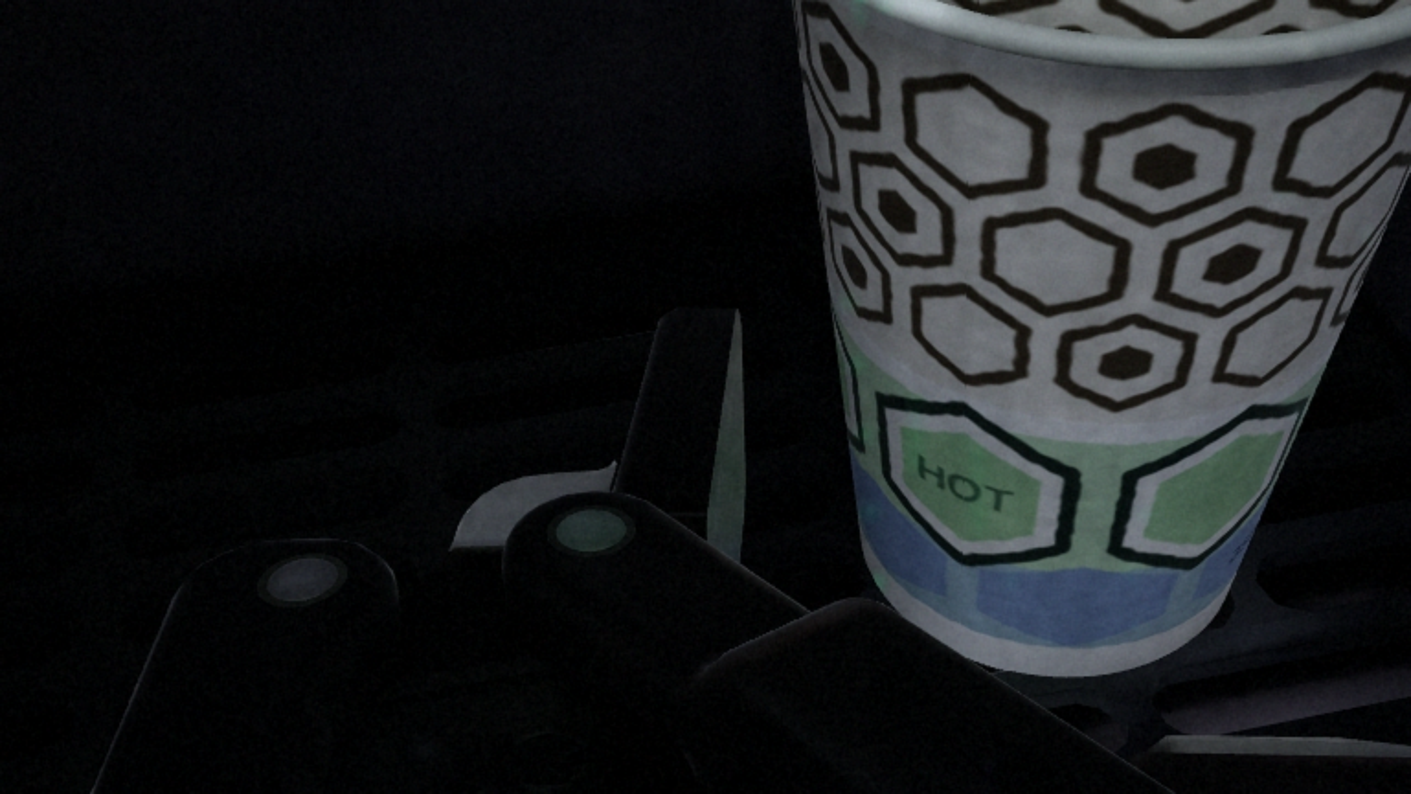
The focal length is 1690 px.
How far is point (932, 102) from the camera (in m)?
0.18
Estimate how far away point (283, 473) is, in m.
0.29
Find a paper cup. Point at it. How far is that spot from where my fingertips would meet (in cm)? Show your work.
Where the fingertips would meet: at (1173, 345), depth ≈ 16.7 cm
Paper cup: at (1000, 250), depth ≈ 19.0 cm
Forward = object depth - fingertip depth = 19.0 - 16.7 = 2.3 cm
Right of the fingertips ≈ -1.3 cm
Down from the fingertips ≈ -1.1 cm
Distance = √(forward² + right² + down²) = √(2.3² + (-1.3)² + (-1.1)²) = 2.9 cm
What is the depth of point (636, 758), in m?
0.11
